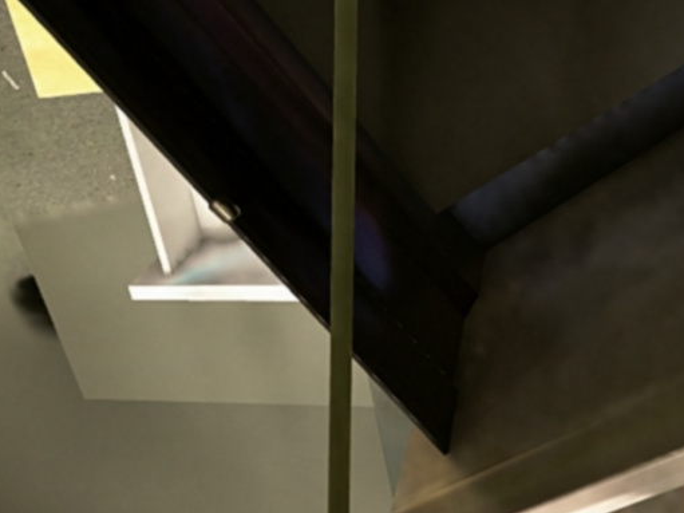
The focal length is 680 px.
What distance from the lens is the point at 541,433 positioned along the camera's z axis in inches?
13.09

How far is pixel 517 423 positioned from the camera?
1.154ft

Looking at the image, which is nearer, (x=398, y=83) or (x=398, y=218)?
(x=398, y=83)

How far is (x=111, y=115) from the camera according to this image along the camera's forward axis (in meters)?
1.707

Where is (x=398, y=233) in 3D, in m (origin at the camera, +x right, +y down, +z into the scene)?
(0.039, -0.017, 0.478)

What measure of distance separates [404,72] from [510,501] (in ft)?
0.838

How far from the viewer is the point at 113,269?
1.959m

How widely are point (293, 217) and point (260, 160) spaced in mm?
45

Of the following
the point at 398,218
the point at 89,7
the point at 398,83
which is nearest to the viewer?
the point at 89,7

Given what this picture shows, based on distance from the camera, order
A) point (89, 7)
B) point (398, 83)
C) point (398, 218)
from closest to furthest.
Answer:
point (89, 7) → point (398, 83) → point (398, 218)

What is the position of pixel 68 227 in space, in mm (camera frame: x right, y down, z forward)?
(-782, -89, 1925)

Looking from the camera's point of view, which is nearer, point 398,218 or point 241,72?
point 241,72

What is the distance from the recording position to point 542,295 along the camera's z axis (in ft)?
1.427

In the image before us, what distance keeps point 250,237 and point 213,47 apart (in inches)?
6.17

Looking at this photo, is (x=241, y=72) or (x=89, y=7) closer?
(x=89, y=7)

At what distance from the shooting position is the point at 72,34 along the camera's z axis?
1.061 feet

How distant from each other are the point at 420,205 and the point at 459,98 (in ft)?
0.360

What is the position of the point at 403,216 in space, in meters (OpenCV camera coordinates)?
(0.044, -0.030, 0.485)

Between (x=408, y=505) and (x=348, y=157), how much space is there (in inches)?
12.24

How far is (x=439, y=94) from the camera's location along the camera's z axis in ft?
1.401

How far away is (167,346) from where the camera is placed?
2.046 m

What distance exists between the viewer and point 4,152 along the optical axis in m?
1.857

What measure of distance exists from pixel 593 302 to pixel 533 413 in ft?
0.259
